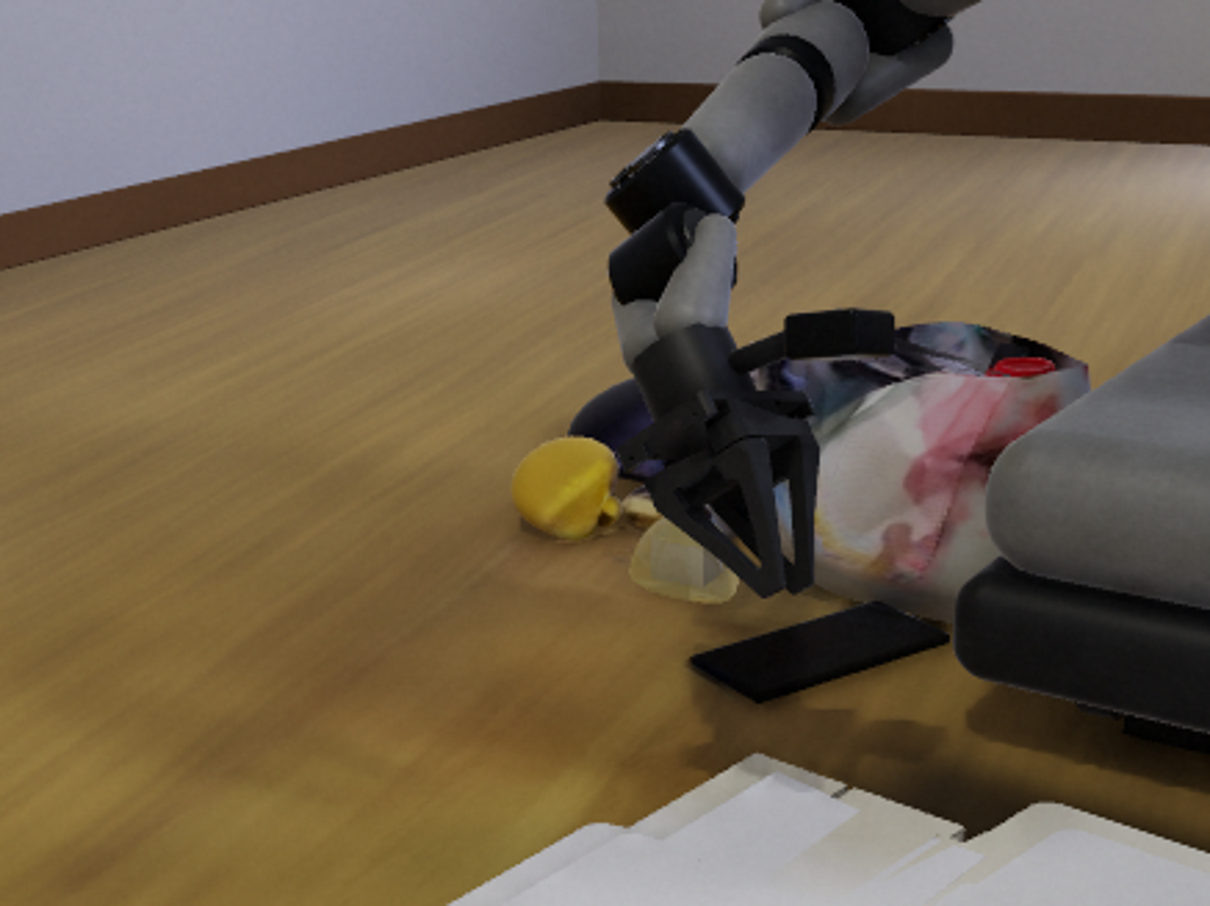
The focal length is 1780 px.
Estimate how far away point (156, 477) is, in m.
1.695
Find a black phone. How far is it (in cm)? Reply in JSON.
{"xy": [854, 630], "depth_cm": 124.6}
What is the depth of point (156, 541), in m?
1.530
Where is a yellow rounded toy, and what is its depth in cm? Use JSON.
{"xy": [563, 497], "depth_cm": 145.5}
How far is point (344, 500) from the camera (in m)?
1.600
